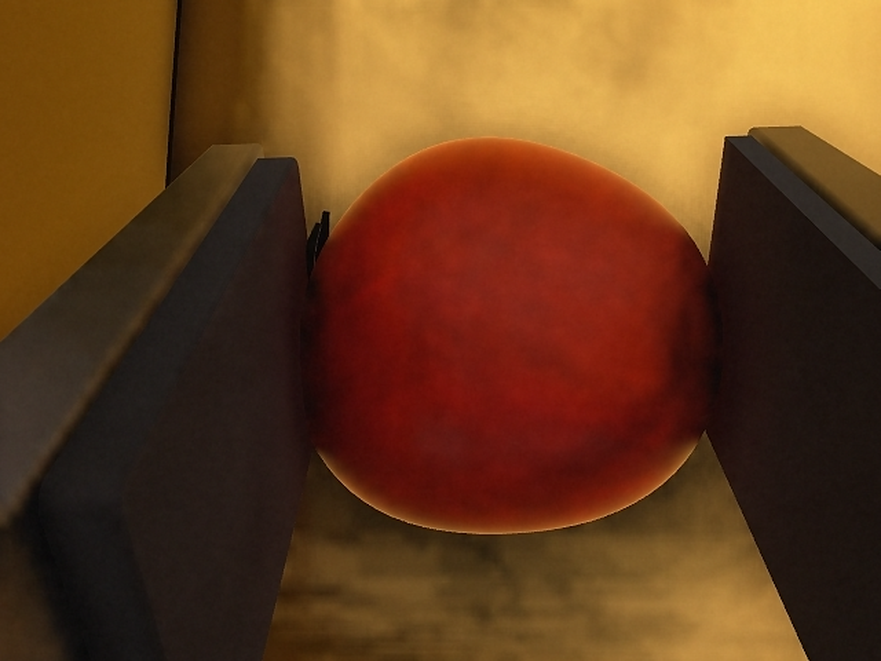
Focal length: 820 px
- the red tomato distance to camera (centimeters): 6
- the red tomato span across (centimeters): 3
